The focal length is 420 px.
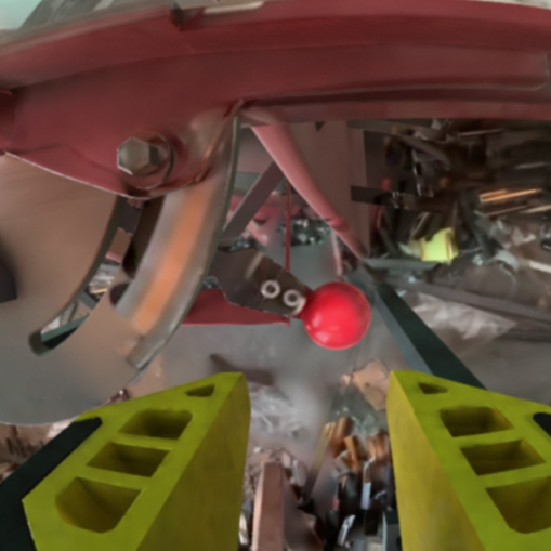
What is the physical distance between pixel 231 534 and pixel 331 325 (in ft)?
0.538

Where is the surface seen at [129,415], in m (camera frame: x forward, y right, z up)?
(0.070, -0.027, -0.026)

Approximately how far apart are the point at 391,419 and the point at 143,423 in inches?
2.11

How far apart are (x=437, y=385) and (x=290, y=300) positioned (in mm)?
169

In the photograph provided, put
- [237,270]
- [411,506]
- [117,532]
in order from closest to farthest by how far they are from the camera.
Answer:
[117,532] → [411,506] → [237,270]

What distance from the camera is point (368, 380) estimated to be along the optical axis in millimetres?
1064

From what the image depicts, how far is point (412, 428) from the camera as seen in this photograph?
0.068 metres

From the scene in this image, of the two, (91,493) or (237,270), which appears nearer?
(91,493)

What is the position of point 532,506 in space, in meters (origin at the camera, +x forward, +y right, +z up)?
(0.048, 0.037, -0.036)

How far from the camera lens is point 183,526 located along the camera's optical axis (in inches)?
2.05

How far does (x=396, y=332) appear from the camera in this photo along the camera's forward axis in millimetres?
663

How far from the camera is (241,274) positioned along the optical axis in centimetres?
24.6

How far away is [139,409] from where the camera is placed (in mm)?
73

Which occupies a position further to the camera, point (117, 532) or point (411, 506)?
point (411, 506)

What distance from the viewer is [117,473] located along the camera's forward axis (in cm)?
5.3

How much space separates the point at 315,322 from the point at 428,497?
0.180 metres

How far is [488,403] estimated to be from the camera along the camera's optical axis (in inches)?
2.61
